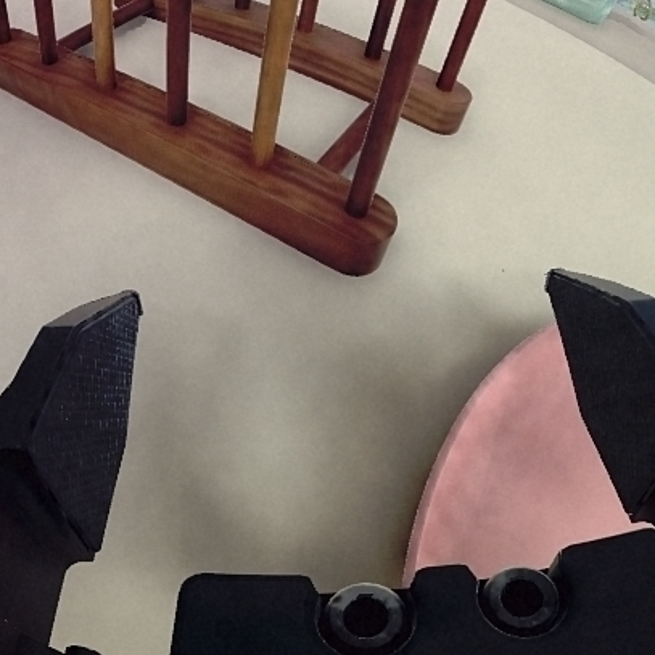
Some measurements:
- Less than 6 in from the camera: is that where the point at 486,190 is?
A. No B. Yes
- A. No
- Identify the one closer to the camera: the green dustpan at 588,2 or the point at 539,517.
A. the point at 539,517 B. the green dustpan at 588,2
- A. the point at 539,517
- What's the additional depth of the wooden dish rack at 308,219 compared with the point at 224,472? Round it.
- 1 in
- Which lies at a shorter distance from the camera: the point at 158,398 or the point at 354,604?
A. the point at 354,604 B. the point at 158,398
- A. the point at 354,604
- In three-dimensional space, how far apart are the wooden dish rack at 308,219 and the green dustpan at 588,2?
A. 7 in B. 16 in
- B. 16 in
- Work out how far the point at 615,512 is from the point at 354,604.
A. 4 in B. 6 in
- B. 6 in
